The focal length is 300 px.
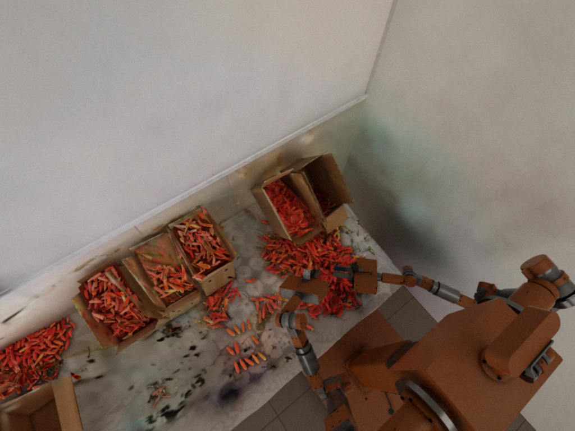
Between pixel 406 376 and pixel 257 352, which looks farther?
pixel 257 352

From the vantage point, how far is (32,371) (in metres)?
1.164

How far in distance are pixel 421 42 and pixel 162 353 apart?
156.4 centimetres

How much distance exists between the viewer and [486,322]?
70.2 centimetres

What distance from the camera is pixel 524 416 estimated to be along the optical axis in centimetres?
177.3

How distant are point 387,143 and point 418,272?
88.4cm

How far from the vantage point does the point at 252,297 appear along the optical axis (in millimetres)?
1336

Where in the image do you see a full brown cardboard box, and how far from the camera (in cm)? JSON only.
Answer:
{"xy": [146, 283], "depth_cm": 111.6}

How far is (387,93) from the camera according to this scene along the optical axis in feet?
4.405

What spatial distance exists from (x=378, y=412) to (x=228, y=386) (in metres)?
0.879

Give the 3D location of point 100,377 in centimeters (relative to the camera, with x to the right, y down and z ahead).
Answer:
(-73.7, 64.2, 118.2)

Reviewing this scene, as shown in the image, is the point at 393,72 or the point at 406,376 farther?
the point at 393,72

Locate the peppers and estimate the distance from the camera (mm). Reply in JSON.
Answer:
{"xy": [204, 260], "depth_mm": 1170}

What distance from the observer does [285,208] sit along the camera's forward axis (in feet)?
4.553

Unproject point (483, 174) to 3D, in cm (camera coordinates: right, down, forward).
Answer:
(76.2, -16.0, 116.2)

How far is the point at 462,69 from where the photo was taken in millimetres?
1021

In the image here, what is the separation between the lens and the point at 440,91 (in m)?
1.129

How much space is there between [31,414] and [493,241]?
6.430 ft

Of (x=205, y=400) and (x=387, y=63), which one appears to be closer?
(x=205, y=400)
